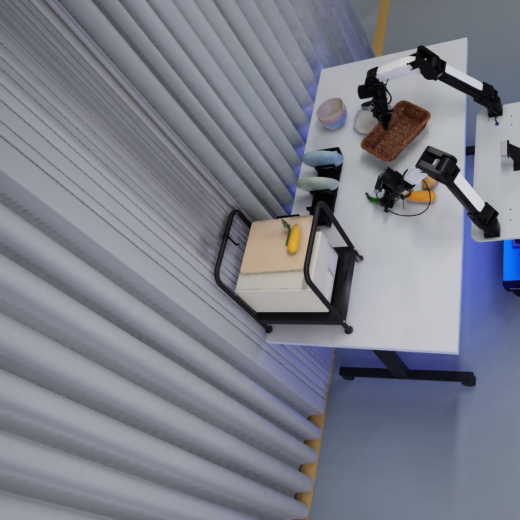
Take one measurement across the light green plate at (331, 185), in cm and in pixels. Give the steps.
Physical span ≈ 19.2 cm
Edges: (296, 185), (339, 183)
Span in the image = √((339 − 296)² + (185 − 183)²) = 43 px
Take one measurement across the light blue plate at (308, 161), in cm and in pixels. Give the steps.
Physical span ≈ 19.0 cm
Edges: (301, 159), (343, 157)
Span in the image = √((343 − 301)² + (159 − 157)²) = 42 px
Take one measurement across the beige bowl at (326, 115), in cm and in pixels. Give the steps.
Physical span ≈ 14.7 cm
Edges: (320, 120), (341, 99)
Span in the image = √((341 − 320)² + (120 − 99)²) = 30 px
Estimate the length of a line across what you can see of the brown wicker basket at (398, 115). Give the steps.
Physical span ≈ 28.9 cm
Edges: (373, 155), (419, 106)
Span in the image = √((419 − 373)² + (155 − 106)²) = 67 px
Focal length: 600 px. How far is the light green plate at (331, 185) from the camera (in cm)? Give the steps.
Depth = focal length × physical span ÷ span in the image = 600 × 19.2 ÷ 43 = 267.9 cm
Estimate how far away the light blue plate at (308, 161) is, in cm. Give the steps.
Depth = focal length × physical span ÷ span in the image = 600 × 19.0 ÷ 42 = 271.4 cm
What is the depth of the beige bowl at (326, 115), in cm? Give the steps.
Depth = focal length × physical span ÷ span in the image = 600 × 14.7 ÷ 30 = 294.0 cm
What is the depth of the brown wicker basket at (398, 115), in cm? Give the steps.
Depth = focal length × physical span ÷ span in the image = 600 × 28.9 ÷ 67 = 258.8 cm
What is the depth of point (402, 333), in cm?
223.5
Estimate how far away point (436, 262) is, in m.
2.314
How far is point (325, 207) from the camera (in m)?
2.188
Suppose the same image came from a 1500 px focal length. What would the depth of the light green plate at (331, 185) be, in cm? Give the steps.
Depth = focal length × physical span ÷ span in the image = 1500 × 19.2 ÷ 43 = 669.8 cm
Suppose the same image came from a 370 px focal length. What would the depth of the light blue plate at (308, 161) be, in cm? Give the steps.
Depth = focal length × physical span ÷ span in the image = 370 × 19.0 ÷ 42 = 167.4 cm
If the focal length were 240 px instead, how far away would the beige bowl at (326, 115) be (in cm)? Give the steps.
Depth = focal length × physical span ÷ span in the image = 240 × 14.7 ÷ 30 = 117.6 cm
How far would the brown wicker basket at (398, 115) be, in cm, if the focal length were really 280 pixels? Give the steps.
Depth = focal length × physical span ÷ span in the image = 280 × 28.9 ÷ 67 = 120.8 cm
